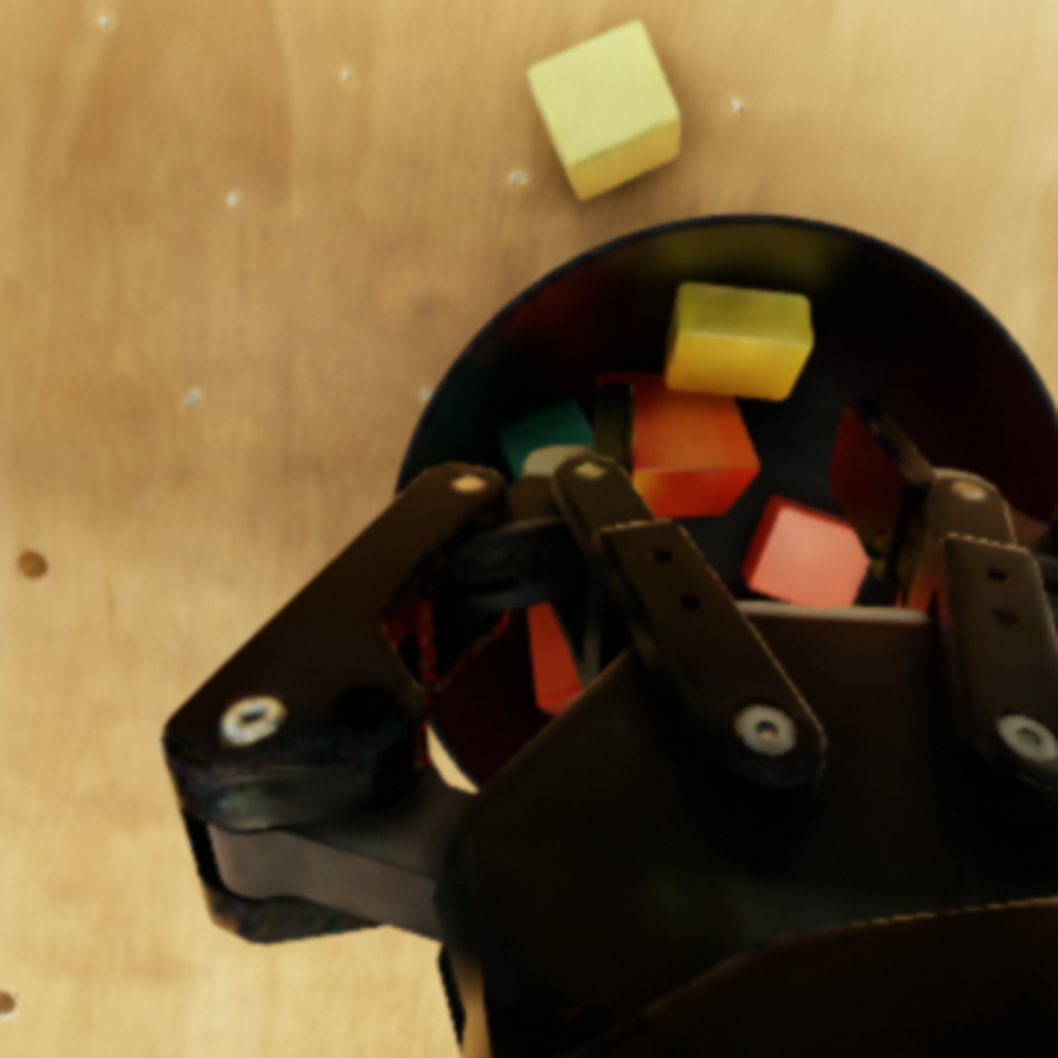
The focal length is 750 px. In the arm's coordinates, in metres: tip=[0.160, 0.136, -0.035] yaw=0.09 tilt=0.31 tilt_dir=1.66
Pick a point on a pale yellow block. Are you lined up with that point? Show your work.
Pale yellow block: at (605, 139)
Going straight down, the gripper lands at: (700, 401)
Offset right in the image ≈ -0.033 m
Offset up in the image ≈ 0.070 m
Image right, in the arm's axes = (cos(yaw), sin(yaw)) = (cos(0.09), sin(0.09)) = (0.996, 0.090)
Image up, in the arm's axes = (-sin(yaw), cos(yaw)) = (-0.090, 0.996)
Move = offset right * image right + offset up * image up = -0.033 * (0.996, 0.090) + 0.070 * (-0.090, 0.996) = (-0.039, 0.067) m
Goal = tip + move = (0.160, 0.136) + (-0.039, 0.067) = (0.121, 0.203) m
Length of the move = sqrt((-0.039)^2 + 0.067^2) = 0.078 m
Lined up (within 0.02 m)? 0.078 >= 0.02, so no
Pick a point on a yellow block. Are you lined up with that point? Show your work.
Yellow block: at (702, 340)
Going straight down, the gripper lands at: (700, 401)
Offset right in the image ≈ -0.003 m
Offset up in the image ≈ 0.018 m
Image right, in the arm's axes = (cos(yaw), sin(yaw)) = (cos(0.09), sin(0.09)) = (0.996, 0.090)
Image up, in the arm's axes = (-sin(yaw), cos(yaw)) = (-0.090, 0.996)
Move = offset right * image right + offset up * image up = -0.003 * (0.996, 0.090) + 0.018 * (-0.090, 0.996) = (-0.005, 0.018) m
Goal = tip + move = (0.160, 0.136) + (-0.005, 0.018) = (0.155, 0.154) m
Length of the move = sqrt((-0.005)^2 + 0.018^2) = 0.019 m
Lined up (within 0.02 m)? 0.019 < 0.02, so yes
